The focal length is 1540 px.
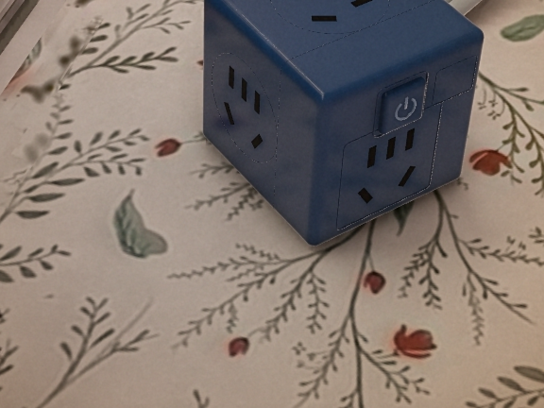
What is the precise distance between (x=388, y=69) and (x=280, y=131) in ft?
0.125

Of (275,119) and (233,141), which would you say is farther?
(233,141)

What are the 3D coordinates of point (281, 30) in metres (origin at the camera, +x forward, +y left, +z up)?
(0.439, -0.003, 0.049)

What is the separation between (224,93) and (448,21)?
7.1 cm

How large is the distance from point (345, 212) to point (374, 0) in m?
0.063

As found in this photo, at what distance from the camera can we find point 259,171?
1.533ft

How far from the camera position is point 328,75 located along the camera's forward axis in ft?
1.397

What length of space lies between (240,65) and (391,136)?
0.049 meters

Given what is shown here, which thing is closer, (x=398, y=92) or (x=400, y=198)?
(x=398, y=92)

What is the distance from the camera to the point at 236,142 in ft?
1.551

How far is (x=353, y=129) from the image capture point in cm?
43.3

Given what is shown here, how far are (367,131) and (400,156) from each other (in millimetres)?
21

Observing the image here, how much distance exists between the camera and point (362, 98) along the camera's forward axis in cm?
42.7

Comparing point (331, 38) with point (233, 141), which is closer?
point (331, 38)

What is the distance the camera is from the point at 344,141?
0.434 metres

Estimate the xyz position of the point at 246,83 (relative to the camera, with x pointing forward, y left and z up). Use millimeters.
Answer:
(452, 8, 35)

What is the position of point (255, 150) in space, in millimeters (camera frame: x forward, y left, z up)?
(464, 5, 16)

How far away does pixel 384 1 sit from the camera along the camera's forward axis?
451 mm

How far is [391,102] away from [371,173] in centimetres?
2.8

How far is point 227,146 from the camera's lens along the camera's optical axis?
1.574ft

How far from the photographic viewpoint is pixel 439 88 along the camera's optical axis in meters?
0.446
